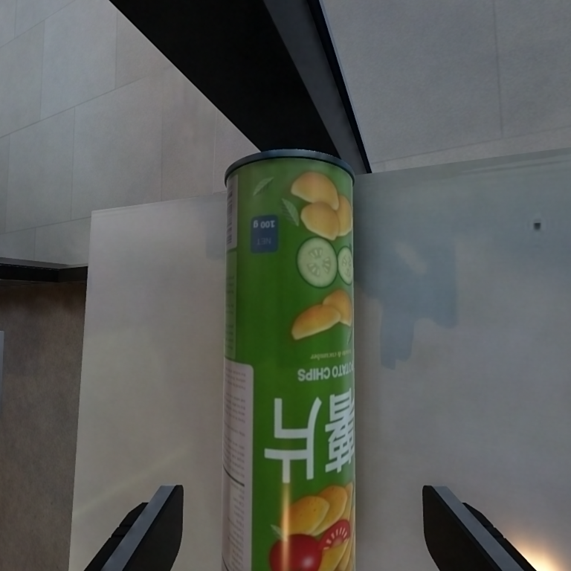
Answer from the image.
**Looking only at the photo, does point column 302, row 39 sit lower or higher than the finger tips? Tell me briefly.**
In the photo, point column 302, row 39 appears higher than the finger tips.

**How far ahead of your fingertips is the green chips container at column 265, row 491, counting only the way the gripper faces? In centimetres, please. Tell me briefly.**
Approximately 1.0 cm.

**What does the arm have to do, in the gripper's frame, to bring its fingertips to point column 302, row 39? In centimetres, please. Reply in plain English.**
0.2 cm to the right, 20.6 cm up and 2.0 cm forward, relative to the hand.

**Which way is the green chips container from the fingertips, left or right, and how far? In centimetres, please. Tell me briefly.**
Should be 1.5 cm to the left.

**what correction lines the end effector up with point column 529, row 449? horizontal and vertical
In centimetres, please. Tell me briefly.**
That's 11.1 cm to the right and 0.5 cm up.

